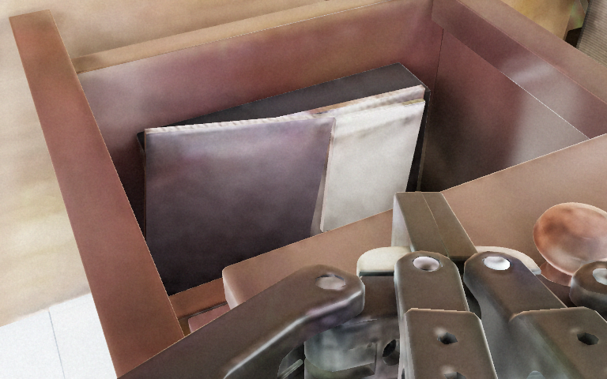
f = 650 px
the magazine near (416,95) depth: 0.670 metres.
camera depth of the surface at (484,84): 0.695 metres.
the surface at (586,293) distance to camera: 0.114 metres.
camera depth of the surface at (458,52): 0.721 metres.
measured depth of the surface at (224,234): 0.666 metres.
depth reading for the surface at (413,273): 0.117 metres.
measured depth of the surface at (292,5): 0.779 metres.
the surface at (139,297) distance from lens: 0.381 metres.
